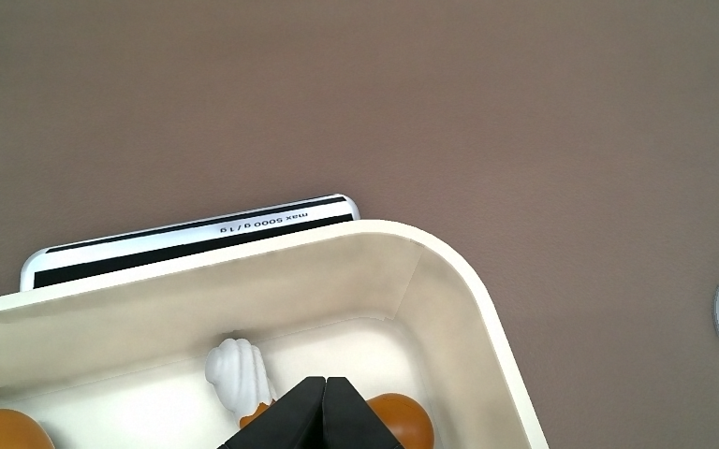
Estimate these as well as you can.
How far off is the orange-brown branching toy at (243, 368) from whoever took this picture, in metres?
0.166 metres.
Find the distance between the spot at (298, 273) and the camera. Use metres.
0.157 metres.
Nearer to camera: the spot at (29, 402), or the spot at (671, 48)?
The spot at (29, 402).
